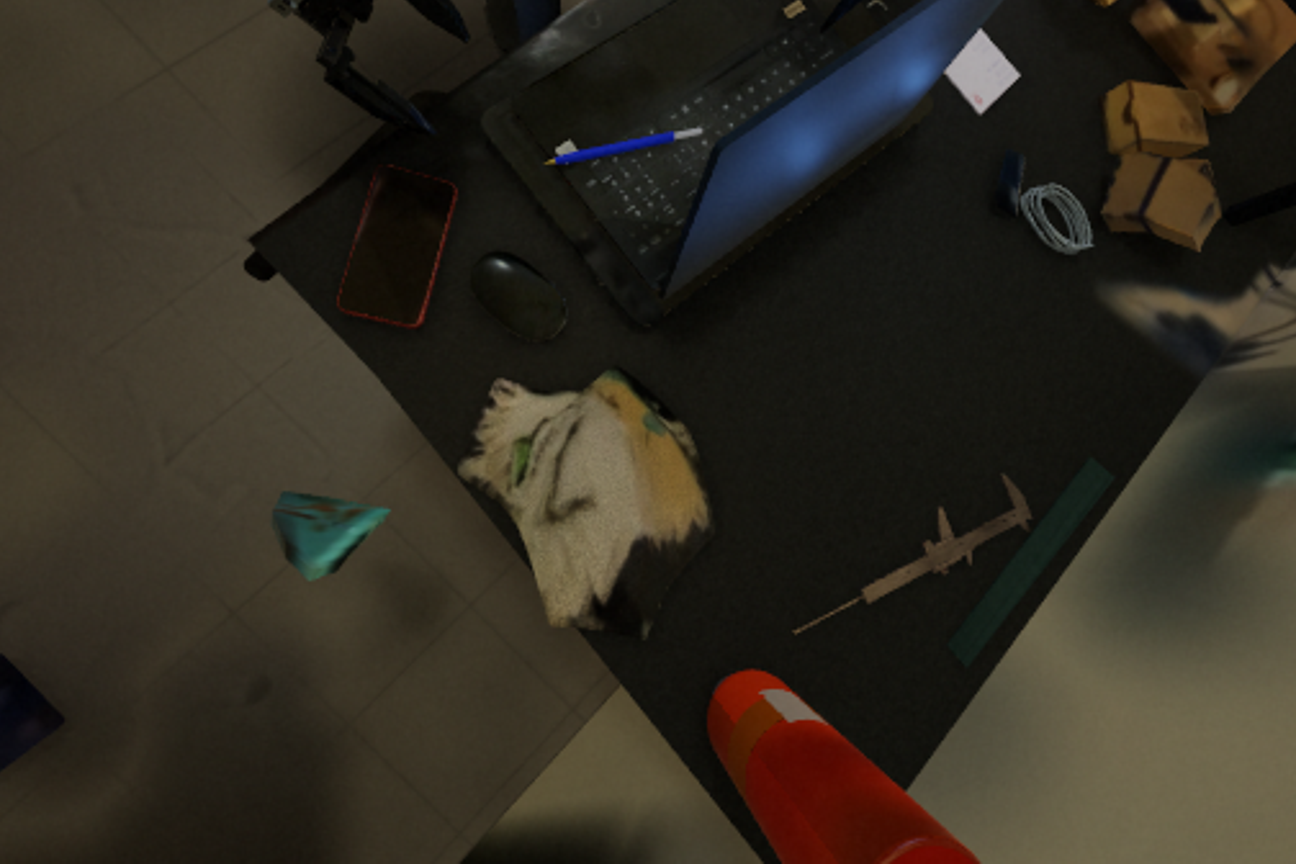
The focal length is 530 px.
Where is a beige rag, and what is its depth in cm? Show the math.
Position in the image: (618, 523)
Opposite edges: (534, 388), (661, 598)
Size in pixels = sqrt((661 - 534)^2 + (598 - 388)^2) = 245 px
Real size: about 23.4 cm
Distance = focal length * real size / size in pixels = 530 * 23.4 / 245 = 50.6 cm
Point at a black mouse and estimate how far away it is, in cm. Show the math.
Position in the image: (505, 273)
Opposite edges: (481, 258), (556, 334)
Size in pixels = sqrt((556 - 481)^2 + (334 - 258)^2) = 107 px
Real size: about 9.8 cm
Distance = focal length * real size / size in pixels = 530 * 9.8 / 107 = 48.5 cm
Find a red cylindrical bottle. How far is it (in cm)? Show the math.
Position in the image: (839, 795)
Opposite edges: (776, 852), (863, 755)
Size in pixels = sqrt((863 - 776)^2 + (852 - 755)^2) = 130 px
Real size: about 7.9 cm
Distance = focal length * real size / size in pixels = 530 * 7.9 / 130 = 32.2 cm
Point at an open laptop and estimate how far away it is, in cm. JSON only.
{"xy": [554, 189], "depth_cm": 51.9}
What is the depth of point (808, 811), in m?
0.312
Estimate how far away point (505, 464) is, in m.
0.491
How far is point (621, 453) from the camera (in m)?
0.488
